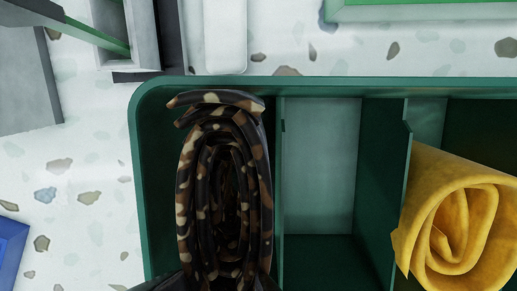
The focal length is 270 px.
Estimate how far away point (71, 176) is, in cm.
20.2
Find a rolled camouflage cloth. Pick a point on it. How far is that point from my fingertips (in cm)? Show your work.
Where the fingertips would meet: pixel (223, 262), depth: about 10.7 cm
Rolled camouflage cloth: pixel (235, 228), depth: about 12.8 cm
Forward = object depth - fingertip depth = 12.8 - 10.7 = 2.1 cm
Right of the fingertips: about 0.3 cm
Down from the fingertips: about -0.7 cm
Distance = sqrt(forward^2 + right^2 + down^2) = sqrt(2.1^2 + 0.3^2 + (-0.7)^2) = 2.2 cm
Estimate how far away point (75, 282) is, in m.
0.222
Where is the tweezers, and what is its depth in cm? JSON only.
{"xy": [32, 13], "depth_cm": 7.3}
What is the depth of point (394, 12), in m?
0.153
